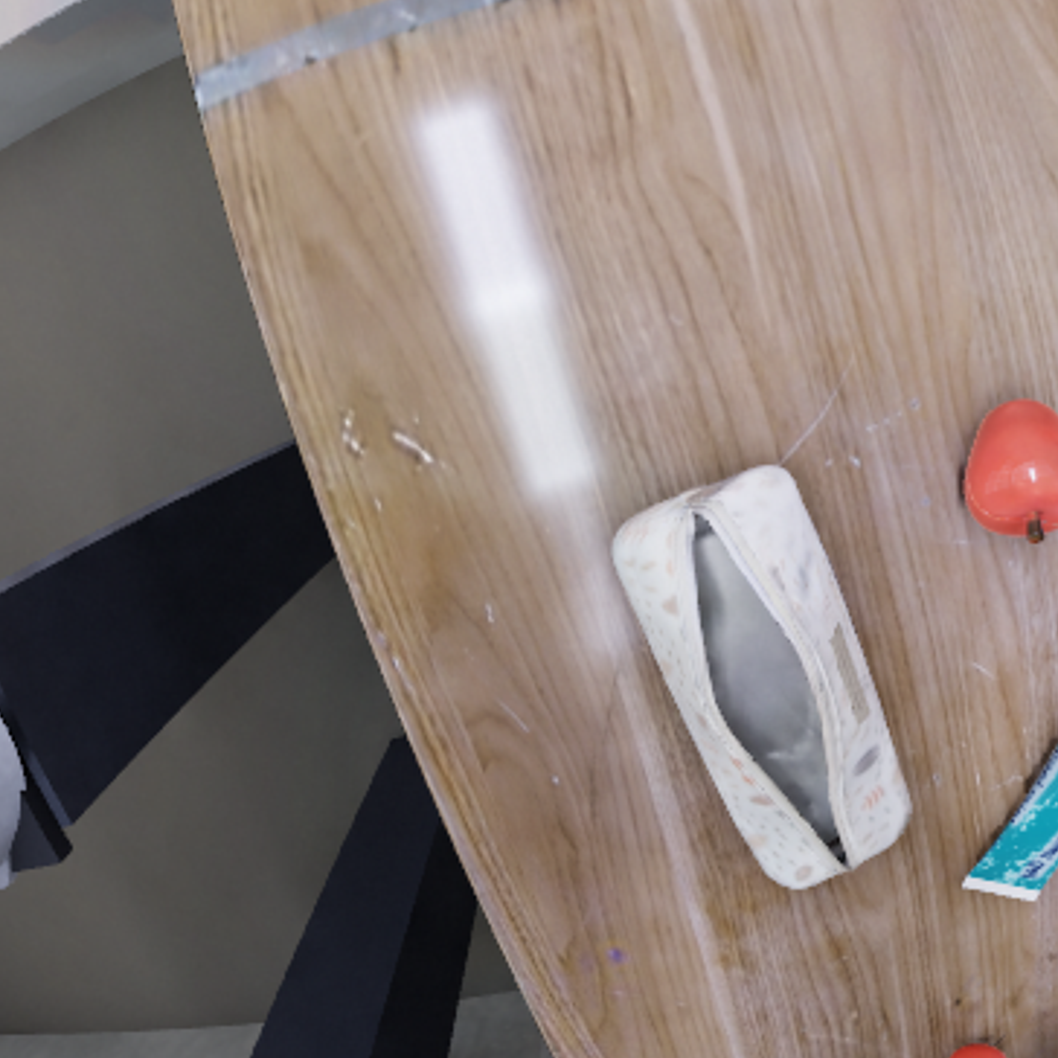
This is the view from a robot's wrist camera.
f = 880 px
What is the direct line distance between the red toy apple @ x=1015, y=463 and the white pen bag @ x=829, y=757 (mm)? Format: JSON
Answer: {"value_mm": 152}
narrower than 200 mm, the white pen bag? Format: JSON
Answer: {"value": true}
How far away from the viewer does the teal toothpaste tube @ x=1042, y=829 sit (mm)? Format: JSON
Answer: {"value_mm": 420}
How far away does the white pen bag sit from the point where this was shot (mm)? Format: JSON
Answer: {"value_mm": 385}
